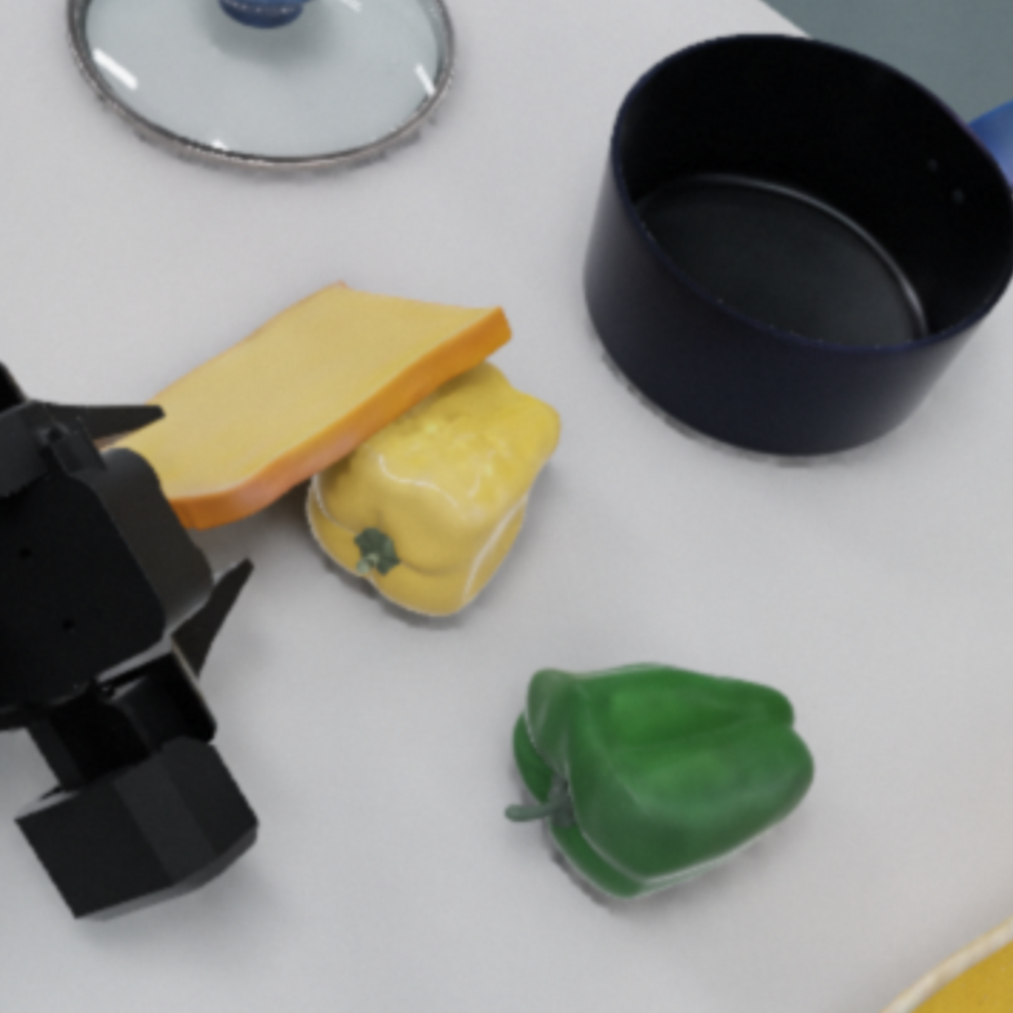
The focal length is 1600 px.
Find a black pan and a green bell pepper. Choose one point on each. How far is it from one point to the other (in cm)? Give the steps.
Black pan: at (800, 318), depth: about 71.4 cm
Green bell pepper: at (709, 763), depth: about 51.5 cm
Difference across the image: about 15.7 cm
Depth difference = 71.4 - 51.5 = 19.9 cm
Total distance = sqrt(difference across the image^2 + depth difference^2) = sqrt(15.7^2 + 19.9^2) = 25.3 cm
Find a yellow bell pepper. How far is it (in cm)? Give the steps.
Pixel: (440, 460)
Edge pixels: (366, 579), (507, 381)
Size in pixels = sqrt((507 - 366)^2 + (579 - 381)^2) = 243 px
Real size: about 8.8 cm
Depth = focal length * real size / size in pixels = 1600 * 8.8 / 243 = 57.9 cm
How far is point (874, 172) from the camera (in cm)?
73.5
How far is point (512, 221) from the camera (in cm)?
70.7
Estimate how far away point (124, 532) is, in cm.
38.3
